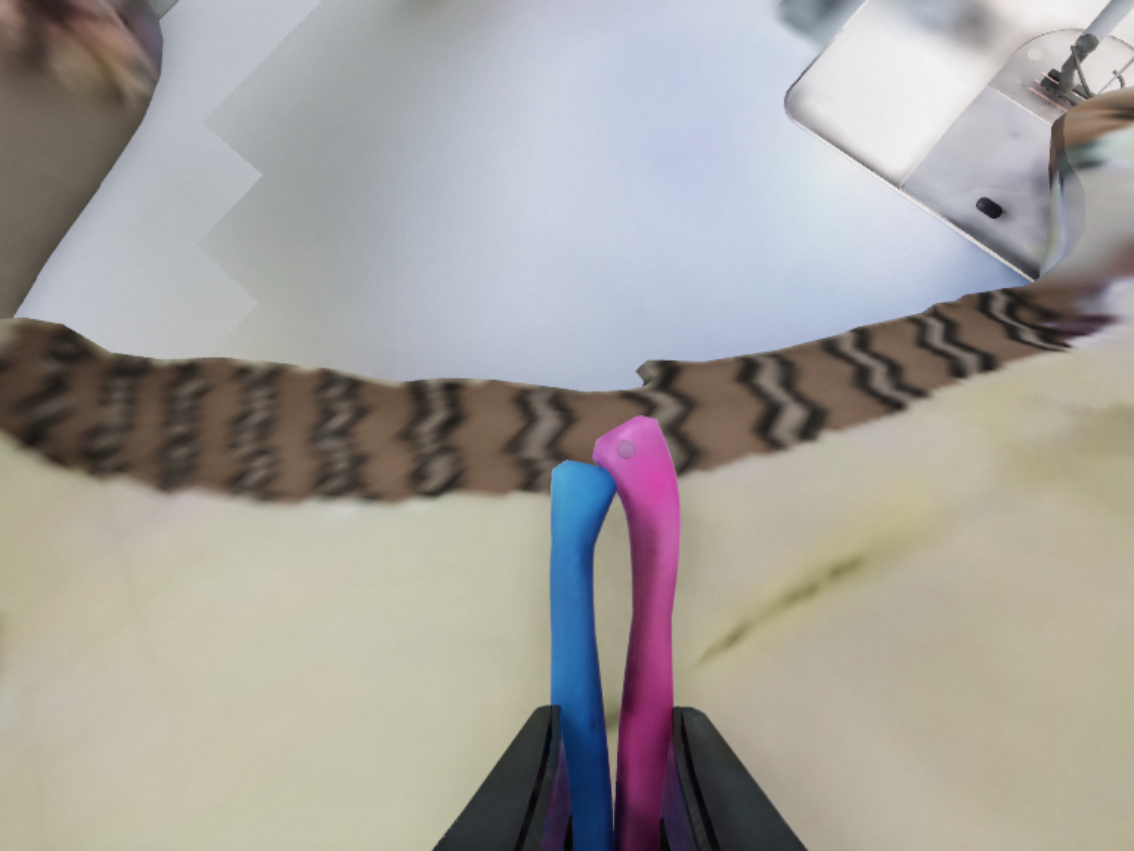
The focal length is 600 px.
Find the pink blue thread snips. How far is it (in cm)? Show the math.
Pixel: (650, 508)
Opposite edges: (550, 633), (671, 633)
Size in pixels = 671 - 550 = 121 px
Actual size ≈ 1.6 cm
Distance from the camera = focal length * actual size / size in pixels = 600 * 1.6 / 121 = 7.9 cm
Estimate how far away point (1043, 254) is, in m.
0.216
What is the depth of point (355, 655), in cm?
11.7
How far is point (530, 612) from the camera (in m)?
0.114
